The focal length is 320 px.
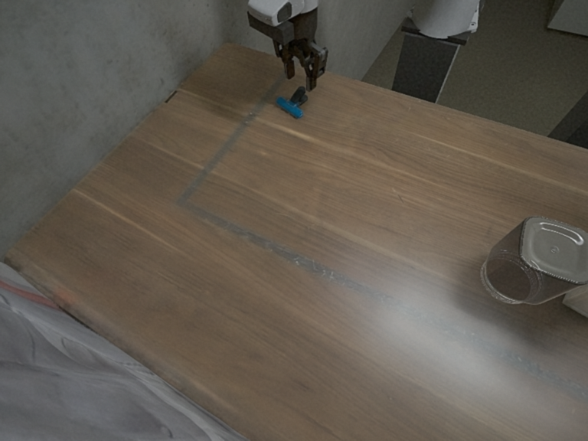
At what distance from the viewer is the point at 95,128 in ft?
2.179

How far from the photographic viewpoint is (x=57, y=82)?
0.569 metres

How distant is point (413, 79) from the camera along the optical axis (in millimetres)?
950

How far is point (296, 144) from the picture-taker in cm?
68.9

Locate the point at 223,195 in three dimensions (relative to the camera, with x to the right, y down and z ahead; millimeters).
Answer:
(-141, -50, 635)

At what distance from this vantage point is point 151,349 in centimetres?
50.0

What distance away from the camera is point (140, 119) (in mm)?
751

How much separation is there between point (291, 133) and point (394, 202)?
0.272 meters

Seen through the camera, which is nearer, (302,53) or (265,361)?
(265,361)

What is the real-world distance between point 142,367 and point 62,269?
0.861 feet

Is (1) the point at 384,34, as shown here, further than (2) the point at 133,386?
Yes

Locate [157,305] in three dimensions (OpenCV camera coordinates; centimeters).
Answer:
(-22.9, 14.2, 53.4)

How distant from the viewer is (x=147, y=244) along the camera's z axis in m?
0.592

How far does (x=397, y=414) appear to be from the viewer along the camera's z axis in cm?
43.9

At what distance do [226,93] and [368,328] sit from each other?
2.055 ft

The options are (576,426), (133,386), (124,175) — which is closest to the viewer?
(133,386)

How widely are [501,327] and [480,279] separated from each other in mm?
76
